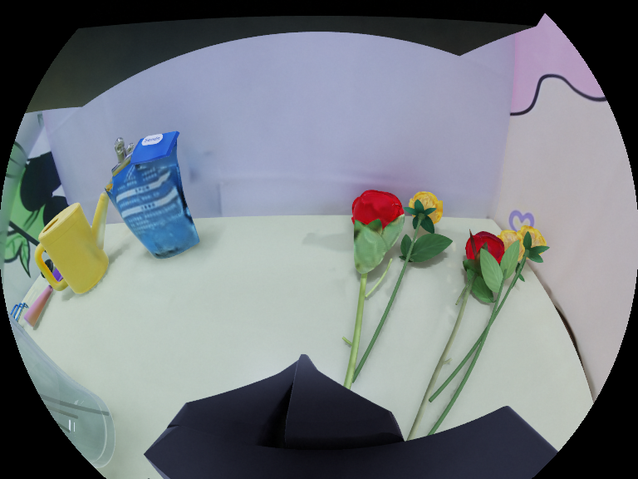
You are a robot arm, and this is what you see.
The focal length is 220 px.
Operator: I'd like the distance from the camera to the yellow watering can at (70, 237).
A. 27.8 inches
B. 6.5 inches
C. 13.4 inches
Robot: B. 6.5 inches
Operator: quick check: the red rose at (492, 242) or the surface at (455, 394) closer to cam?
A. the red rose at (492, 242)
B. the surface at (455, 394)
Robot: B. the surface at (455, 394)
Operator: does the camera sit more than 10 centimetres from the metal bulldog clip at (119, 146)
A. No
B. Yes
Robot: B. Yes
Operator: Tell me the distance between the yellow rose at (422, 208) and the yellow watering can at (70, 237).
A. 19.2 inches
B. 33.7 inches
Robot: A. 19.2 inches
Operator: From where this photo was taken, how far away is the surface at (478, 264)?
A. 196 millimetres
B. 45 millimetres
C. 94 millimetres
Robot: A. 196 millimetres
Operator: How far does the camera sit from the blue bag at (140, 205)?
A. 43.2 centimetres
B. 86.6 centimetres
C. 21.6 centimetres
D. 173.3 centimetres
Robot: C. 21.6 centimetres
